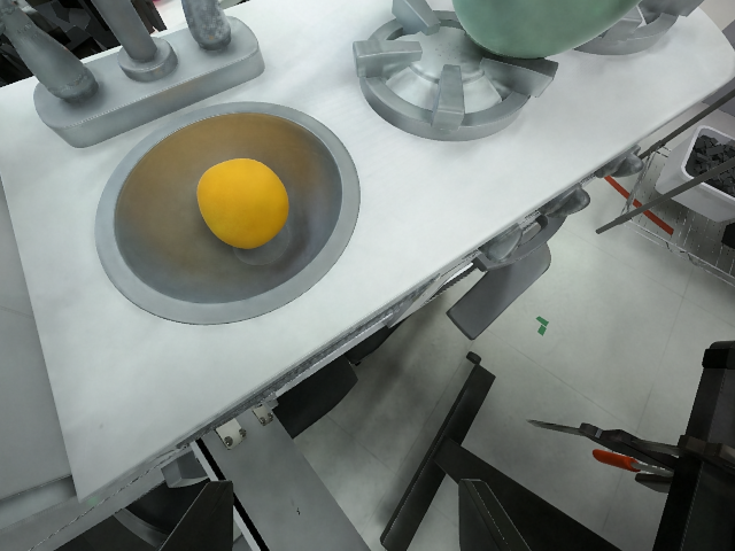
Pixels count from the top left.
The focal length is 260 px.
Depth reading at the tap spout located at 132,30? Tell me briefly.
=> Roughly 15.1 centimeters from the viewpoint.
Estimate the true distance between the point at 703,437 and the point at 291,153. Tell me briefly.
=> Straight line: 47.4 centimeters.
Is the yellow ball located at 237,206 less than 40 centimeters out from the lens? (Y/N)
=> Y
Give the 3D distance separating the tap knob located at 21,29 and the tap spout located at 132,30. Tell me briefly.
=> Best guess: 5.2 centimeters.
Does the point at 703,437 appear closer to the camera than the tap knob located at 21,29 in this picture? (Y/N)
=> N
